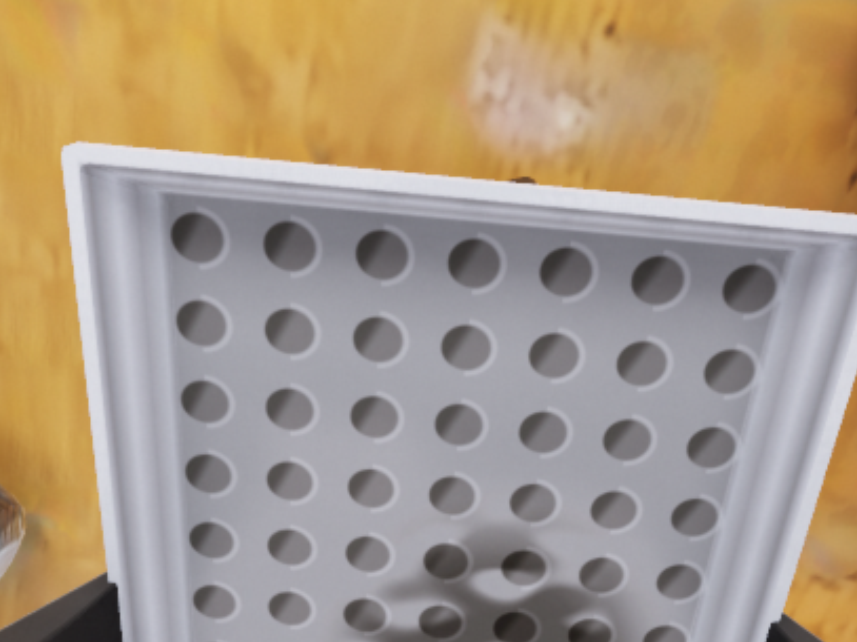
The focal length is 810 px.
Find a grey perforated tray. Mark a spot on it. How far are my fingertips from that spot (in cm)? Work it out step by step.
Where the fingertips would meet: at (440, 623), depth ≈ 10.8 cm
Grey perforated tray: at (420, 474), depth ≈ 10.2 cm
Forward = object depth - fingertip depth = 10.2 - 10.8 = -0.6 cm
Right of the fingertips ≈ -0.2 cm
Down from the fingertips ≈ -2.1 cm
Straight-line distance = √(forward² + right² + down²) = √((-0.6)² + (-0.2)² + (-2.1)²) = 2.2 cm
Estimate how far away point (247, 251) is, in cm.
9.1
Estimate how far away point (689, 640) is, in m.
0.112
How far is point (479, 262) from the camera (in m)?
0.091
